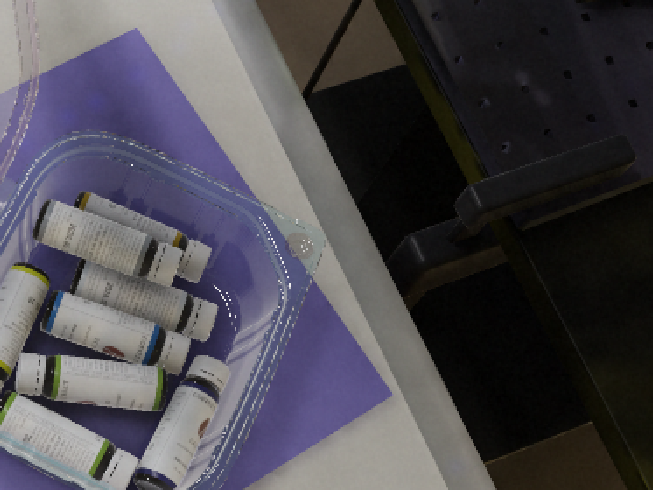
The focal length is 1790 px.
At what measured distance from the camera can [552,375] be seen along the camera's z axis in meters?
1.717

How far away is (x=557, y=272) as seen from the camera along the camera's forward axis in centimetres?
102.3

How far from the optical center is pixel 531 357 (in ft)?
5.638

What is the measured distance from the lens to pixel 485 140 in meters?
1.027

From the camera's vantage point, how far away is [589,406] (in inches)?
39.98

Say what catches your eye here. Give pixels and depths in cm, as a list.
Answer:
- navy banded bottle (163, 445): 91.1 cm
- green banded bottle (132, 394): 91.8 cm
- blue banded bottle (121, 338): 92.8 cm

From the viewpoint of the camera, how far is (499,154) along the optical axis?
1.025 metres

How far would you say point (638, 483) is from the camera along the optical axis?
0.996 meters

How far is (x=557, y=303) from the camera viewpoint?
3.331 ft
